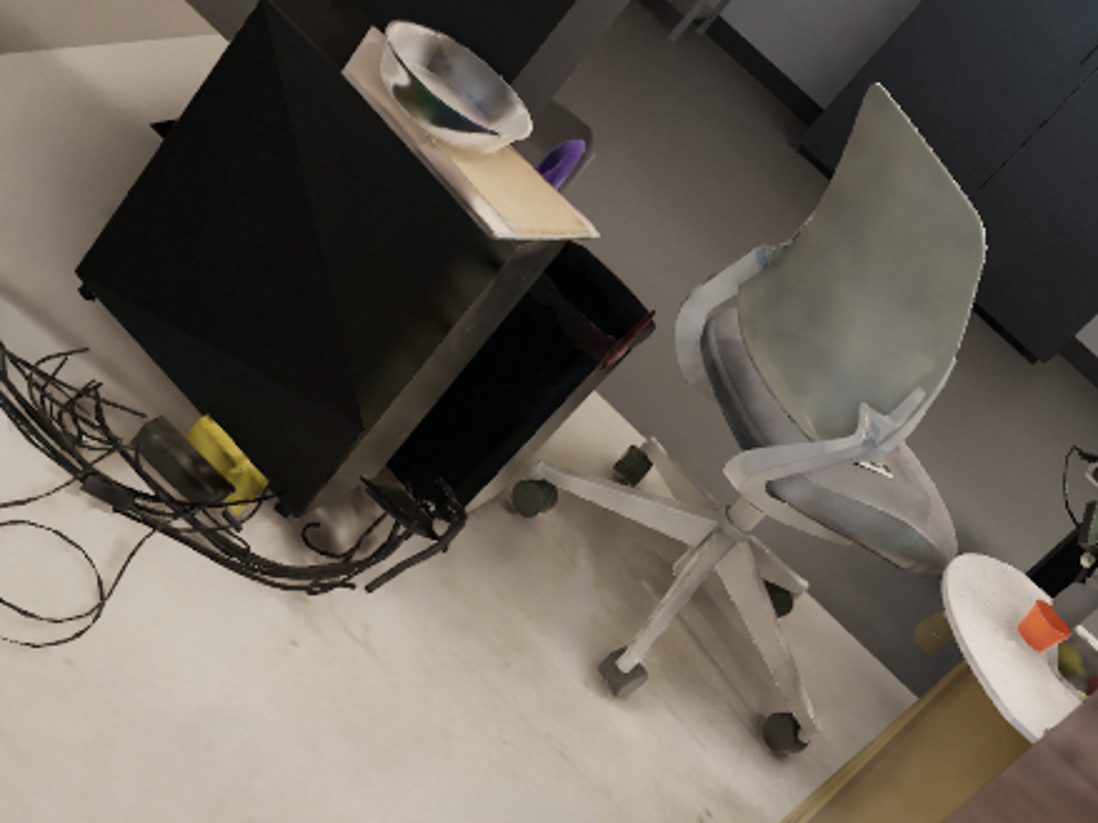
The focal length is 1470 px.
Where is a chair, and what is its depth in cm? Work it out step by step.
Location: (886, 266)
Opposite edges: (603, 680), (985, 252)
Span in the image = sqrt((985 - 603)**2 + (680 - 252)**2) = 574 px
Physical span ~ 83.6 cm
Depth = focal length * physical span / span in the image = 1470 * 83.6 / 574 = 214.1 cm
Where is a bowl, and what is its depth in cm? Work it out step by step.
Location: (421, 63)
Opposite edges: (385, 43), (514, 139)
Span in the image = sqrt((514 - 385)**2 + (139 - 43)**2) = 161 px
Physical span ~ 20.5 cm
Depth = focal length * physical span / span in the image = 1470 * 20.5 / 161 = 187.2 cm
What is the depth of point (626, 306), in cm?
227.1
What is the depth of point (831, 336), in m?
2.160
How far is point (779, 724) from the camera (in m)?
2.350
